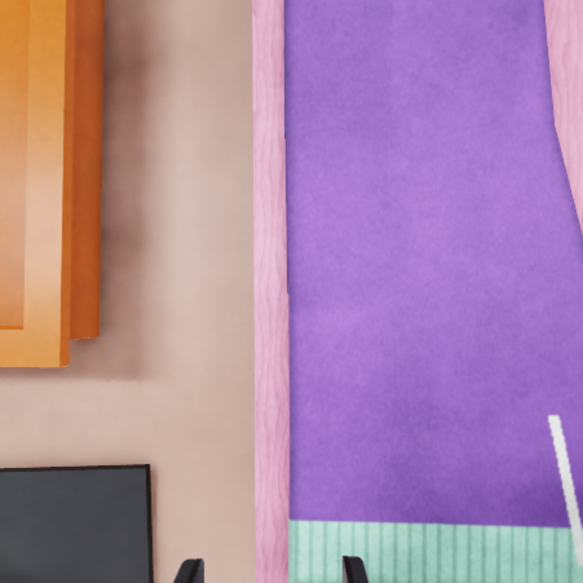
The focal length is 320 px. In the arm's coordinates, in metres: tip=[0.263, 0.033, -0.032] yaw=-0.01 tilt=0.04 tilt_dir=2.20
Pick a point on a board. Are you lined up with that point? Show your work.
Board: pixel (272, 244)
Going straight down, the gripper lands at: (284, 484)
Error right in the picture: about -0.007 m
Error up in the picture: about 0.123 m
Picture right, in the arm's axes = (cos(yaw), sin(yaw)) = (cos(-0.01), sin(-0.01)) = (1.000, -0.010)
Picture up, in the arm's axes = (-sin(yaw), cos(yaw)) = (0.010, 1.000)
Move = error right * picture right + error up * picture up = -0.007 * (1.000, -0.010) + 0.123 * (0.010, 1.000) = (-0.006, 0.123) m
New position = tip + move = (0.263, 0.033) + (-0.006, 0.123) = (0.257, 0.156) m
Distance to move = sqrt((-0.006)^2 + 0.123^2) = 0.123 m
Lined up (within 0.02 m)? 0.123 >= 0.02, so no
